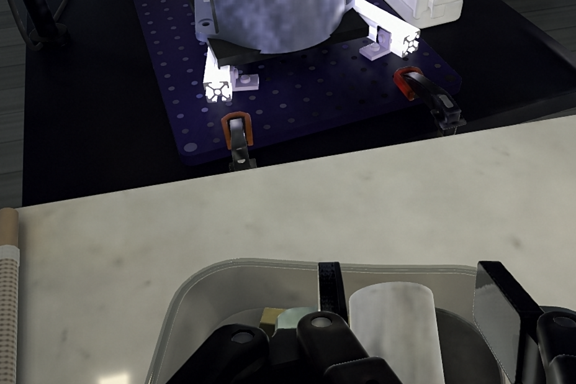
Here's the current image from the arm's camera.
### Work out how far the gripper fingertips are from point <157, 132>. Tell me briefly.
From the end effector fingertips to point <157, 132> it is 40.3 cm.

### What's the left-right separation from the fingertips to point <420, 72>? Tell me briefly.
The side offset from the fingertips to point <420, 72> works out to 8.1 cm right.

### So how far away from us is point <247, 94> in this picture? Tell me briefly.
From the lens, point <247, 94> is about 53.2 cm away.

### Sideways move to line up with point <247, 94>, please. Tell me briefly.
Centering the tool tip on point <247, 94> calls for a sideways translation of 9.9 cm left.

